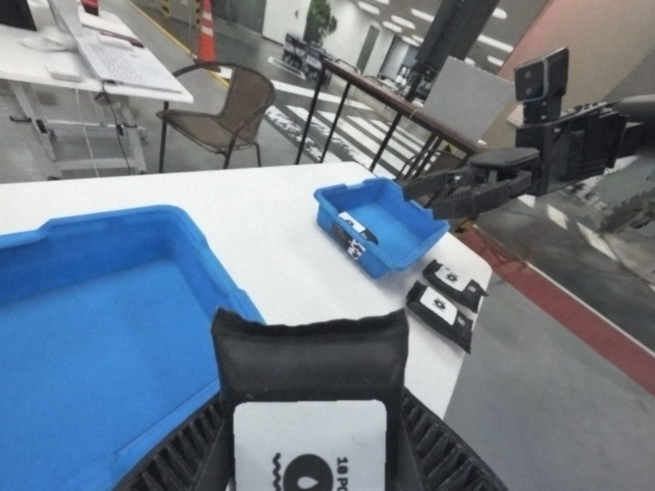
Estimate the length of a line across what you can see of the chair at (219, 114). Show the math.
Real span ≈ 57.1 cm
Opposite edges: (160, 118), (265, 112)
Span in pixels = √((265 − 160)² + (118 − 112)²) = 105 px
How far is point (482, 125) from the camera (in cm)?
103.3
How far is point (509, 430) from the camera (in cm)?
114.0
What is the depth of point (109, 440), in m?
0.184
